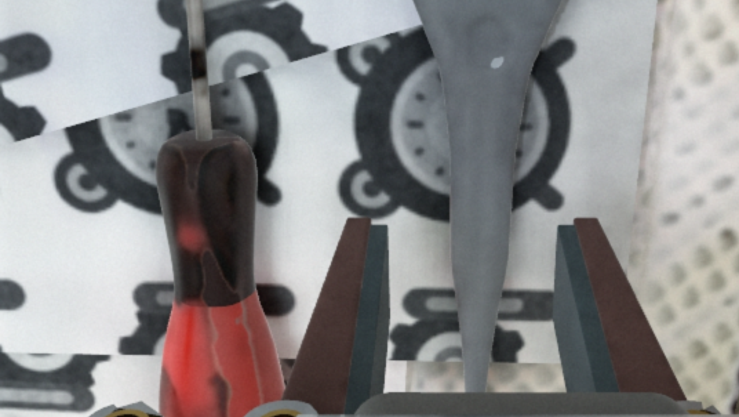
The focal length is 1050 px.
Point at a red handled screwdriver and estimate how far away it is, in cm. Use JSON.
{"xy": [221, 297], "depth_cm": 21.3}
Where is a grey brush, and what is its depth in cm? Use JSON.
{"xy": [483, 36], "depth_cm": 20.0}
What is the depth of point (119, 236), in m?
0.226
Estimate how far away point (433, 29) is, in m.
0.200
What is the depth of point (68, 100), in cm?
20.8
